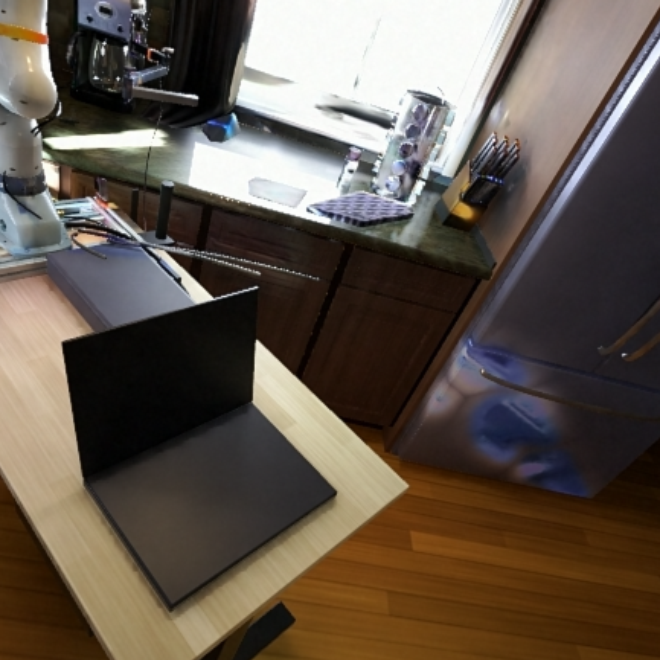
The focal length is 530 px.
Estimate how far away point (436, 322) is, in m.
1.850
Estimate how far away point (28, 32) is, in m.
1.003
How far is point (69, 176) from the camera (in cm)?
155.3
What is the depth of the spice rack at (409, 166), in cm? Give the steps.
Real span ~ 18.4 cm
Edge pixels: (388, 132), (438, 151)
Span in the image = sqrt((438 - 388)**2 + (151 - 132)**2) = 53 px
Depth = focal length * real span / span in the image = 530 * 18.4 / 53 = 184.0 cm
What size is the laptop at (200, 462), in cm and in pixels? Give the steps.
Real span ~ 40.8 cm
Edge pixels: (144, 318), (239, 563)
Span in the image = sqrt((239 - 144)**2 + (563 - 318)**2) = 263 px
